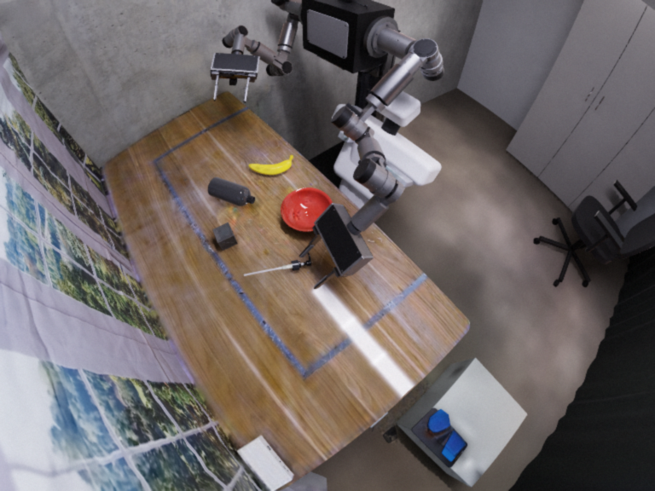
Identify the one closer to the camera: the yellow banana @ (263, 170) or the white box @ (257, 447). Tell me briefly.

the white box

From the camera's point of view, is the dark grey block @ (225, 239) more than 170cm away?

no

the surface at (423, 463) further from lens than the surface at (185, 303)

yes

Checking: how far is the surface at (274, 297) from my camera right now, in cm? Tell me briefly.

83.4cm from the camera.

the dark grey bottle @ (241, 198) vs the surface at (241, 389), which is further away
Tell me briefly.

The dark grey bottle @ (241, 198), I'd say.

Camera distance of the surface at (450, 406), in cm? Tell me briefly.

I'd say 116.4cm.

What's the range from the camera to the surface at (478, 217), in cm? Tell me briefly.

Depth: 202.2cm.

